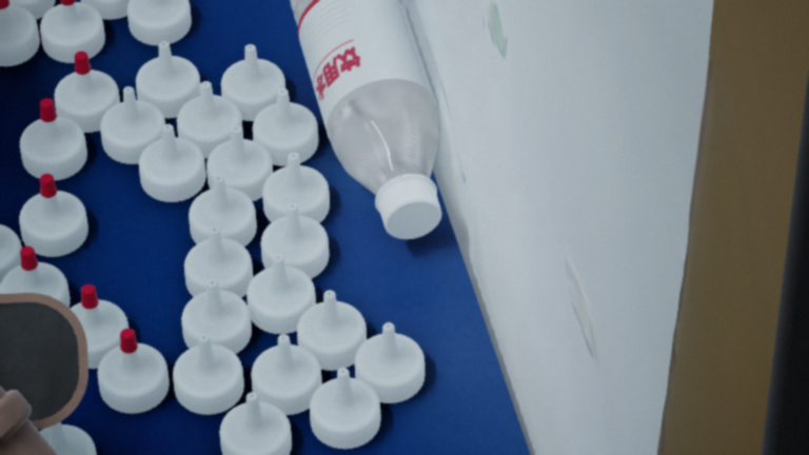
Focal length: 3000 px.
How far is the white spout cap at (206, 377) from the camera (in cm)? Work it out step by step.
Physical size ≈ 3.5 cm
Opposite edges: (178, 358), (238, 400)
Size in pixels = √((238 - 178)² + (400 - 358)²) = 73 px
Depth = focal length · physical size / size in pixels = 3000 · 3.5 / 73 = 143.8 cm
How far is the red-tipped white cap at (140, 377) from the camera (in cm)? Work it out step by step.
Physical size ≈ 3.3 cm
Opposite edges: (98, 382), (168, 375)
Size in pixels = √((168 - 98)² + (382 - 375)²) = 70 px
Depth = focal length · physical size / size in pixels = 3000 · 3.3 / 70 = 141.4 cm
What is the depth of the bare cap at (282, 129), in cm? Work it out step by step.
Physical size ≈ 3.4 cm
Opposite edges: (262, 110), (311, 155)
Size in pixels = √((311 - 262)² + (155 - 110)²) = 67 px
Depth = focal length · physical size / size in pixels = 3000 · 3.4 / 67 = 152.2 cm
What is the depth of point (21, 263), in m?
1.43
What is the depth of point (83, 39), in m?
1.56
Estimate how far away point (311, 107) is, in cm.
154.2
